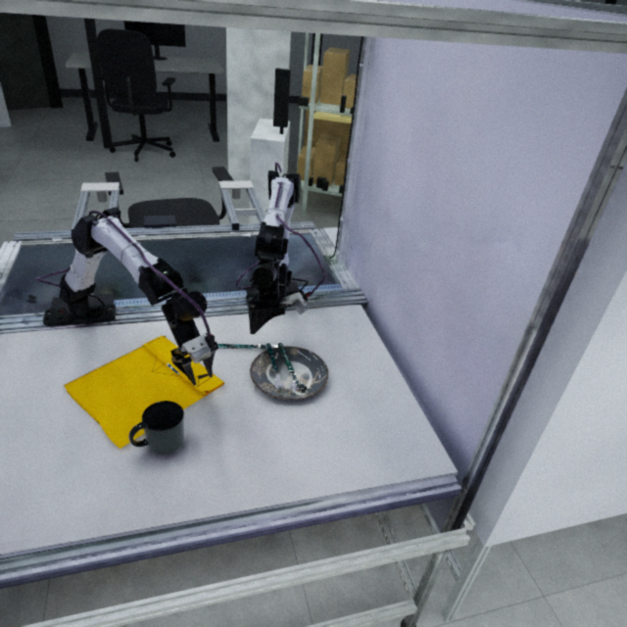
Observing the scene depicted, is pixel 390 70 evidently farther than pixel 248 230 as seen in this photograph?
No

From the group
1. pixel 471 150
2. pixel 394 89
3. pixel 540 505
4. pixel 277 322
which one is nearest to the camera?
pixel 471 150

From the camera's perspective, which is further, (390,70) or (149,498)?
(390,70)

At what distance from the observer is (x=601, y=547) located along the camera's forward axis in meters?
1.881

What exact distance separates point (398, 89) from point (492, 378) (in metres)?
0.838

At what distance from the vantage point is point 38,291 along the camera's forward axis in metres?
1.635

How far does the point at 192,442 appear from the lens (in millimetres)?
1175

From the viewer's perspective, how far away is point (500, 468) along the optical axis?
4.084ft

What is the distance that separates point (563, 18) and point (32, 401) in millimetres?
1308

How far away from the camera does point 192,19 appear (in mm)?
449

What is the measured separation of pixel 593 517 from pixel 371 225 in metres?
1.088

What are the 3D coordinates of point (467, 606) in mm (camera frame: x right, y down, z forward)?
(514, 978, 1660)

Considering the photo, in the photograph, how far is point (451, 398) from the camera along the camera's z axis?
1.251m

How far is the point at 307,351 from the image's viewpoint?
57.37 inches

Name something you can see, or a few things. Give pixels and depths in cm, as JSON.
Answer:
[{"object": "grey plate", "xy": [310, 371], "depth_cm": 140.3}]

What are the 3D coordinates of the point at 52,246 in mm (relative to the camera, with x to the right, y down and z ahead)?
(-986, -253, 1880)

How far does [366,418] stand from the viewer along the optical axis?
4.211 ft

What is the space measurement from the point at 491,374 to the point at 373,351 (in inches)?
18.87
